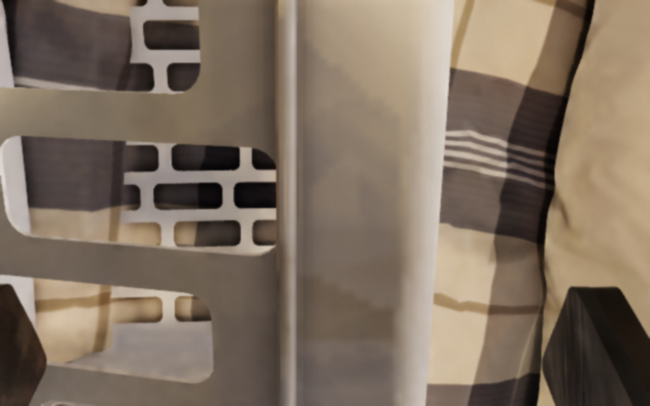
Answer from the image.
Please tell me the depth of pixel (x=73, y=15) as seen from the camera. 425 millimetres.
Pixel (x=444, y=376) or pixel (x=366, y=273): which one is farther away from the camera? Pixel (x=444, y=376).
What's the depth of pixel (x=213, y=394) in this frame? 135 millimetres.
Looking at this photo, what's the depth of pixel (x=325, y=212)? 94 millimetres.
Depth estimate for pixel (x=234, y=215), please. 502 millimetres.
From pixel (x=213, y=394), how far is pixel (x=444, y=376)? 490 millimetres.
